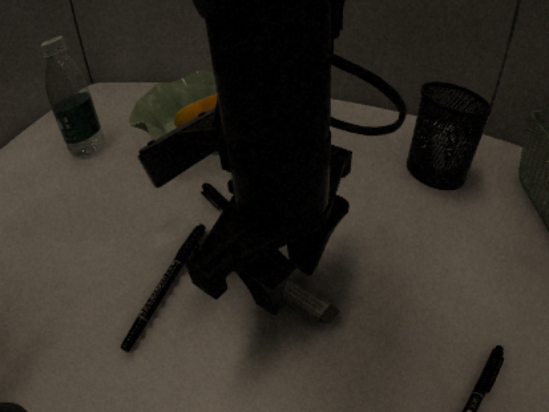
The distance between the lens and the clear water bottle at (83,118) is 43.4 centimetres.
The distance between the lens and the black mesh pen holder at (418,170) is 41.0 centimetres.
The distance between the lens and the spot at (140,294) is 29.0 centimetres.
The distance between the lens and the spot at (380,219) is 35.1 centimetres.
